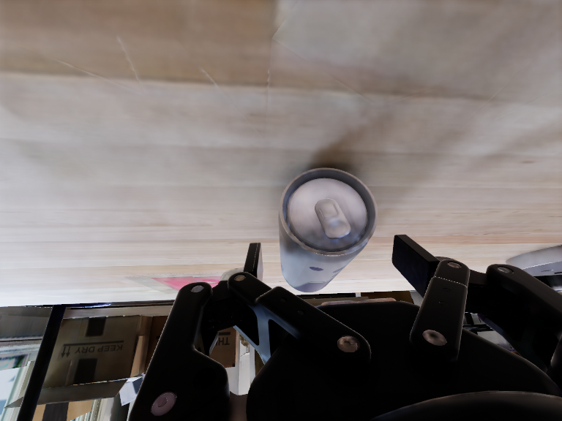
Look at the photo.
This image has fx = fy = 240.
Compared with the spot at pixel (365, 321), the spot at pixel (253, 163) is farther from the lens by 1.9 in.
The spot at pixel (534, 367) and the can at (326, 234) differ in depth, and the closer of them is the spot at pixel (534, 367).
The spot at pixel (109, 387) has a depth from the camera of 39.0 in.
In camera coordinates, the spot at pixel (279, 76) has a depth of 3.4 in.
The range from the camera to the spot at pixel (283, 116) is 4.1 in.
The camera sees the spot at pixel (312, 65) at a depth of 3.3 in.
